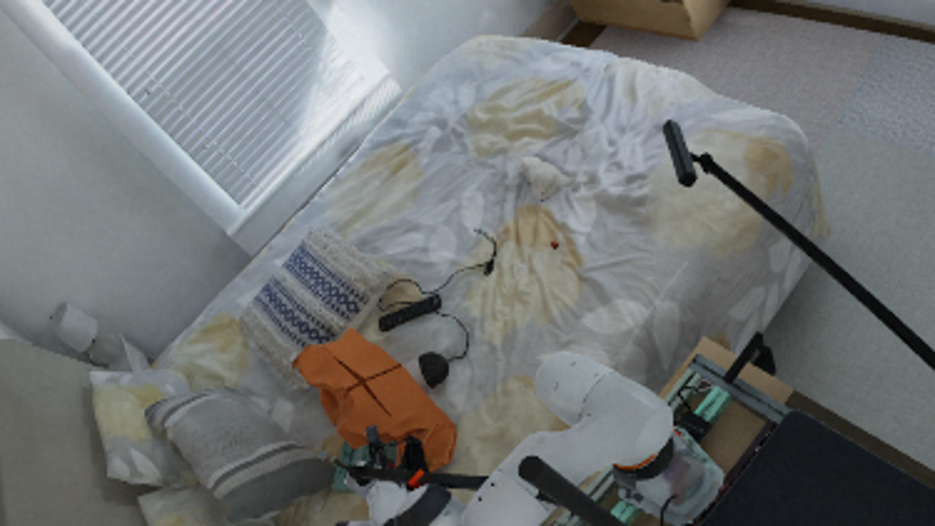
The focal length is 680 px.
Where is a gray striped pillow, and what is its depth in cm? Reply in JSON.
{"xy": [213, 422], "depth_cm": 179.5}
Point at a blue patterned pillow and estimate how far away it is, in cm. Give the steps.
Location: (317, 272)
Opposite edges: (266, 360), (358, 249)
Span in pixels = √((358 − 266)² + (360 − 249)²) = 144 px
Physical span ≈ 46.2 cm
Distance from the camera = focal length × physical span / span in pixels = 680 × 46.2 / 144 = 218.2 cm
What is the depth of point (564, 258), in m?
1.840
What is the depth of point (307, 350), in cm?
180.5
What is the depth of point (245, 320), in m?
2.213
